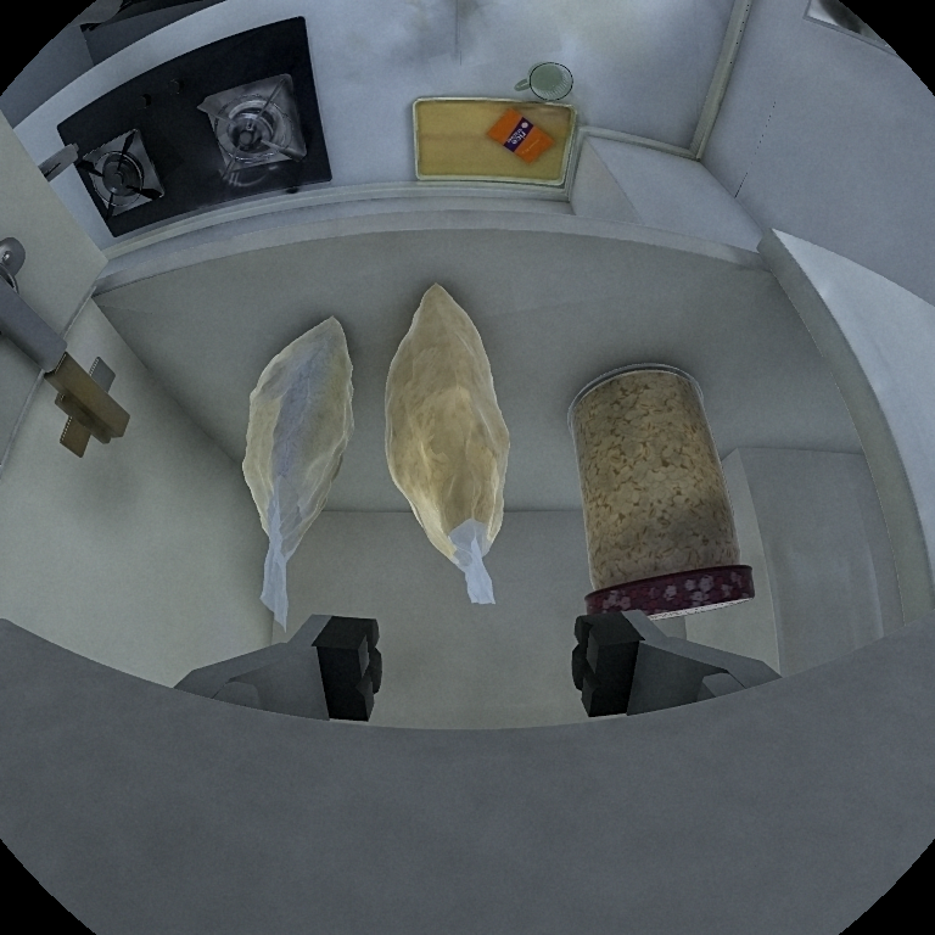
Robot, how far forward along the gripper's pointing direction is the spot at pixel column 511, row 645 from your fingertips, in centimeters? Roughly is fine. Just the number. 31
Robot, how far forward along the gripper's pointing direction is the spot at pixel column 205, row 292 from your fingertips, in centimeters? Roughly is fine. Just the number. 9
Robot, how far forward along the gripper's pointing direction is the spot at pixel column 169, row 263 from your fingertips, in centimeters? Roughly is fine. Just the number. 8
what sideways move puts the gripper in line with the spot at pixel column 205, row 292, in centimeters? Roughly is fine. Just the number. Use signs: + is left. 14
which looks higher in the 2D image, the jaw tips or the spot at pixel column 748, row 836 The jaw tips
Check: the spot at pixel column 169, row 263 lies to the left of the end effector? Yep
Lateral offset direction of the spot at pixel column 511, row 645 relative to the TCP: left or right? right
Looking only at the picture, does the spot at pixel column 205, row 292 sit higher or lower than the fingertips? Higher
